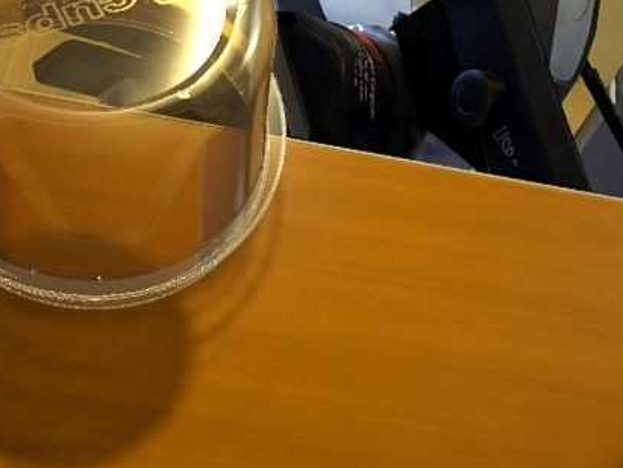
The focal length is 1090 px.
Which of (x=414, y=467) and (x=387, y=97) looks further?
(x=387, y=97)

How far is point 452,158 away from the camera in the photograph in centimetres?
51.0

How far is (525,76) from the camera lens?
0.434m

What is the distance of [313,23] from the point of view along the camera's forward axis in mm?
459

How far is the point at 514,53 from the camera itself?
436 millimetres

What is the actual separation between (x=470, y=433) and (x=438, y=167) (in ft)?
0.295

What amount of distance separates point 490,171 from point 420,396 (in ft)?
0.494

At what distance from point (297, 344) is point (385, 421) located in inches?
1.34

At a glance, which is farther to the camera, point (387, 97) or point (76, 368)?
point (387, 97)

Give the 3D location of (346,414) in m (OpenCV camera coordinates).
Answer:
(0.010, 0.052, 0.313)

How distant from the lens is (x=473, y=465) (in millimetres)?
312

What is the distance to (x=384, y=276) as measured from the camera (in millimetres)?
336

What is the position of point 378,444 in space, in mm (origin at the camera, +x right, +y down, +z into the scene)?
(19, 60, 311)

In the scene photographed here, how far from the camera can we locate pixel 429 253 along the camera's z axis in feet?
1.124

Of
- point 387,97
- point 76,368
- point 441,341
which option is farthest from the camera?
point 387,97

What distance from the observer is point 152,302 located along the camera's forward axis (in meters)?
0.320

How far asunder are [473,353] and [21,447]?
5.29 inches

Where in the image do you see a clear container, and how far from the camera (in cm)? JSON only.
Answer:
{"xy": [50, 143], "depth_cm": 25.5}
